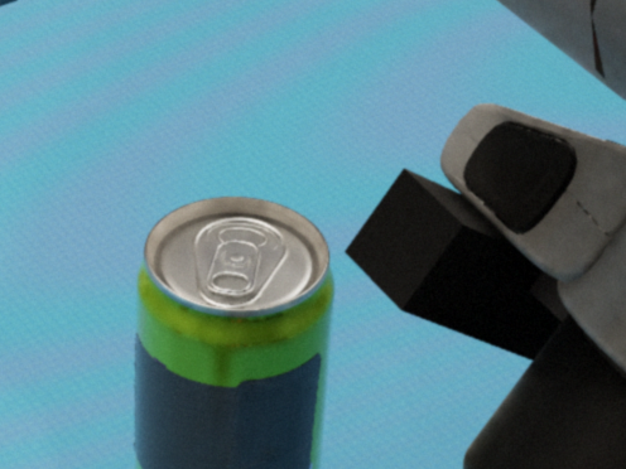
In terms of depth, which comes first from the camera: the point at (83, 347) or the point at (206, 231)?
The point at (206, 231)
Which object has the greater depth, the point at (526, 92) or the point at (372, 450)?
The point at (526, 92)
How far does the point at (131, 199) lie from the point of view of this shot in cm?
Around 89.7 cm
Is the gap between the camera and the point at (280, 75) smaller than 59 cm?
No
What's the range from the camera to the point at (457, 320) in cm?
Around 52.9 cm
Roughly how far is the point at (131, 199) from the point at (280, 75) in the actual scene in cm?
Around 11.3 cm
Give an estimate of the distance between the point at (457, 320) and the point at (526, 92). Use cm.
Around 45.9 cm
